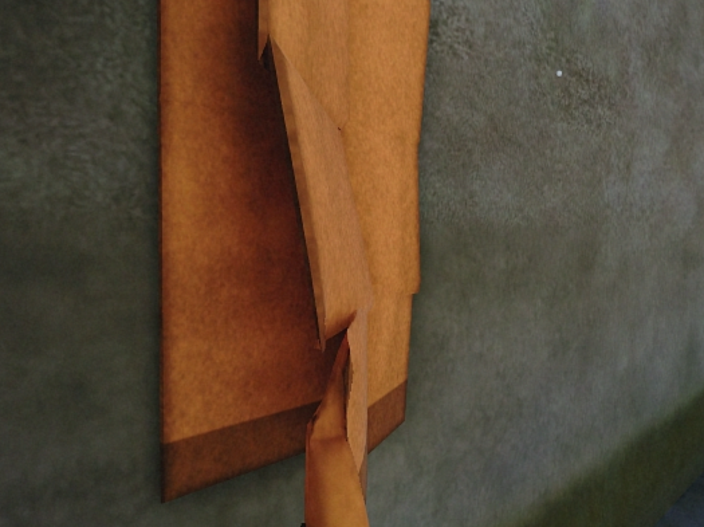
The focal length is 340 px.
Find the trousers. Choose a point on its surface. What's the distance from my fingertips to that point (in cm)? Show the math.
Where the fingertips would meet: at (331, 516), depth ≈ 8.6 cm
Trousers: at (272, 121), depth ≈ 15.2 cm
Ahead = object depth - fingertip depth = 15.2 - 8.6 = 6.6 cm
Right of the fingertips ≈ -2.6 cm
Down from the fingertips ≈ -12.3 cm
Total distance = sqrt(ahead^2 + right^2 + down^2) = sqrt(6.6^2 + (-2.6)^2 + (-12.3)^2) = 14.2 cm
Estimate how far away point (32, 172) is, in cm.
11.4
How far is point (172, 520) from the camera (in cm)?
14.1
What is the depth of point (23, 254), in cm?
11.4
